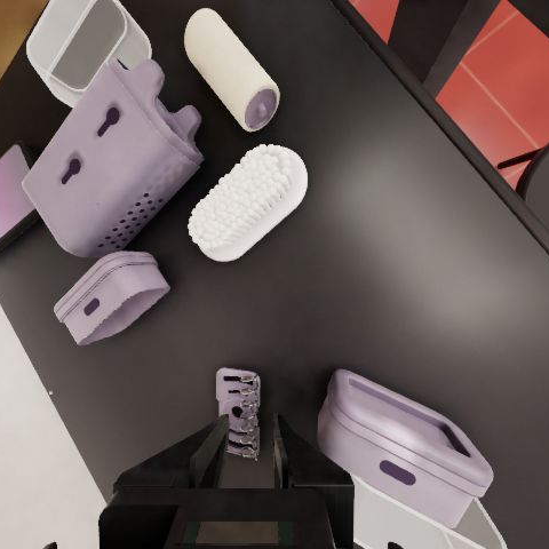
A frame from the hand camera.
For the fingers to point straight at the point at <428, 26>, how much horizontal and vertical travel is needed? right by 5.7 in, then up by 12.0 in
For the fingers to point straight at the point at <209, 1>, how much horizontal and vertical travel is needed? left by 1.2 in, then up by 11.5 in
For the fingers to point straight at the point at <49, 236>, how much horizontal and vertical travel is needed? left by 7.7 in, then up by 5.3 in
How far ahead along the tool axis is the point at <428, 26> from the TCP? 2.0 in
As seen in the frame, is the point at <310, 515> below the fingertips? yes
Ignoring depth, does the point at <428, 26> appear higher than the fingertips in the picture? yes
